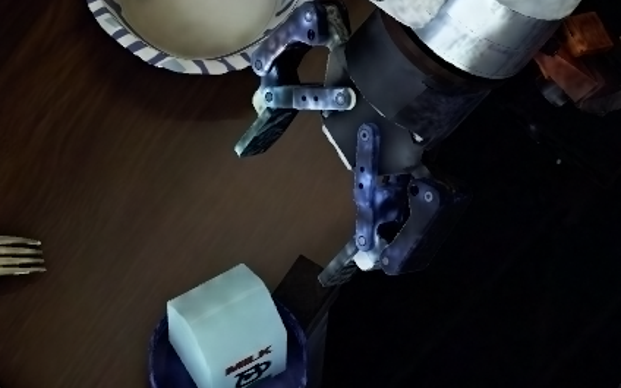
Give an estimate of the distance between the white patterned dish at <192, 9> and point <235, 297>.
0.24 m
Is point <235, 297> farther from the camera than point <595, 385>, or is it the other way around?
point <595, 385>
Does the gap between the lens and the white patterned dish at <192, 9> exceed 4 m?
no
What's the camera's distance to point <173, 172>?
1.74 m
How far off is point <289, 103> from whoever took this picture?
1.56 m
